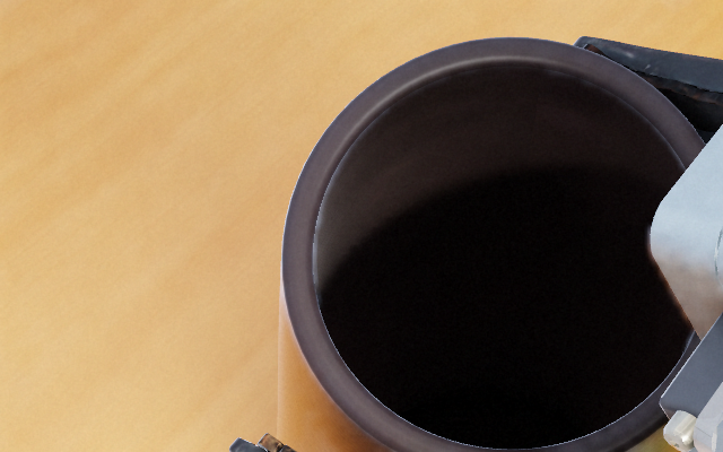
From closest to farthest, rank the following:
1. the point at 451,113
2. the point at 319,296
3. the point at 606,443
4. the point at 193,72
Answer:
the point at 606,443 < the point at 451,113 < the point at 319,296 < the point at 193,72

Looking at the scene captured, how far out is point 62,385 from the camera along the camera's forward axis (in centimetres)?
58.0

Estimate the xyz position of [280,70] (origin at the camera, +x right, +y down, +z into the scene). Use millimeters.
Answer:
(-23, -43, 615)

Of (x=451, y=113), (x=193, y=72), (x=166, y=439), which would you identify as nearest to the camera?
(x=451, y=113)

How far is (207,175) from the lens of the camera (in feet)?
1.978

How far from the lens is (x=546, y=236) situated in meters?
0.458

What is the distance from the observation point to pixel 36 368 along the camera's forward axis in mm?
581

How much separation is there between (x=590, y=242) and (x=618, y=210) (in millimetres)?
26

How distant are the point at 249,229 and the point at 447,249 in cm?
13.7

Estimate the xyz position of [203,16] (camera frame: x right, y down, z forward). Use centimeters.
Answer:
(-4.4, -5.9, 62.2)

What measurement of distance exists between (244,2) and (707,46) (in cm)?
13.1

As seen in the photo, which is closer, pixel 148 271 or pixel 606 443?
pixel 606 443

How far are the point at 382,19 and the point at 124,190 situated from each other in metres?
0.088

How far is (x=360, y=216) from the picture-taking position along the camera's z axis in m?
0.419

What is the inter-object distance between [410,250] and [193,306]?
0.140 metres

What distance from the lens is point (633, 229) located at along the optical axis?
1.399 ft

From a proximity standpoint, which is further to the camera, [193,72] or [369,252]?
[193,72]

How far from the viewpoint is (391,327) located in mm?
504

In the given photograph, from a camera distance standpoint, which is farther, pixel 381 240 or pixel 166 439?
pixel 166 439

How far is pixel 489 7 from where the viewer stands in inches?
24.51

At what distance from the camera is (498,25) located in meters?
0.620

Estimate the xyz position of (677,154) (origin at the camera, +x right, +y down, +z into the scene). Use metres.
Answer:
(0.054, -0.012, 0.376)

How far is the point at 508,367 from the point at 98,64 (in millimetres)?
152
